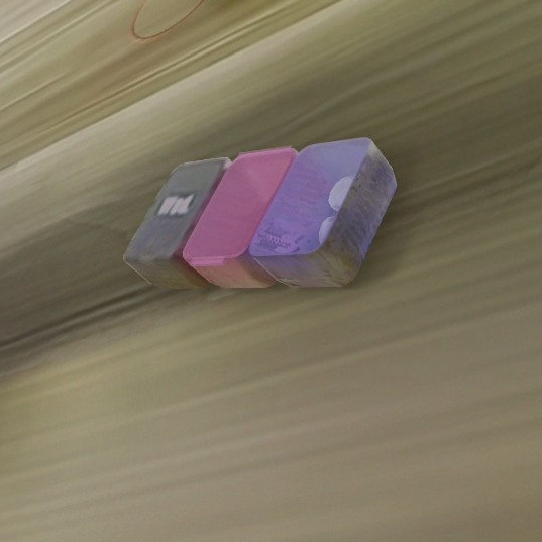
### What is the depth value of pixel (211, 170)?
329 millimeters.

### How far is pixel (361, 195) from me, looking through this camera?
282 millimeters.

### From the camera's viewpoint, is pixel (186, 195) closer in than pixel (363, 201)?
No.

